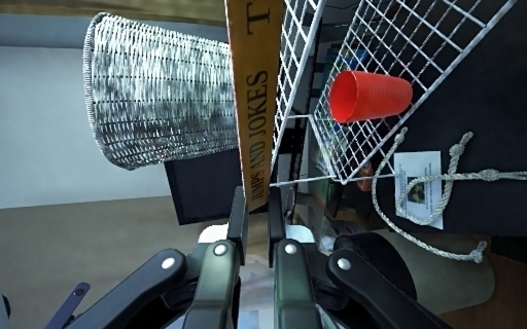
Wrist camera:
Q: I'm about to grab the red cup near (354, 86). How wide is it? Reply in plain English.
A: I'd say 6.4 centimeters.
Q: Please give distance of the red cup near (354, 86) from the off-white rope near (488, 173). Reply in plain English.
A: I'd say 28.7 centimeters.
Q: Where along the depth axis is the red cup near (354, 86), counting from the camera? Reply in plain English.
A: About 34.1 centimeters.
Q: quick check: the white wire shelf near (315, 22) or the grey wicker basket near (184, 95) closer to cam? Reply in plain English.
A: The white wire shelf is the nearer one.
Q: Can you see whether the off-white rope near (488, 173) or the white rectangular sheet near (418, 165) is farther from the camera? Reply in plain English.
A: The white rectangular sheet, I'd say.
